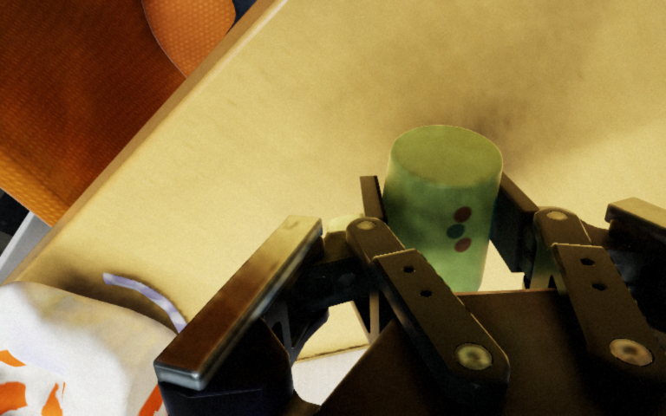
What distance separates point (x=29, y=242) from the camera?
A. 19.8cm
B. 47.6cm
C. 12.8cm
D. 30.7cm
B
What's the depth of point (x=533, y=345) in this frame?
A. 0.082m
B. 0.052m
A
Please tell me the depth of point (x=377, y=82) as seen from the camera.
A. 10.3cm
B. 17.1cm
B
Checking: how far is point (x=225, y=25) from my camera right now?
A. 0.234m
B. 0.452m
B
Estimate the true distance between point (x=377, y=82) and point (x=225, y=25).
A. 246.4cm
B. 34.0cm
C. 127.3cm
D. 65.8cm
B
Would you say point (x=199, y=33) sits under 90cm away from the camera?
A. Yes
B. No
A
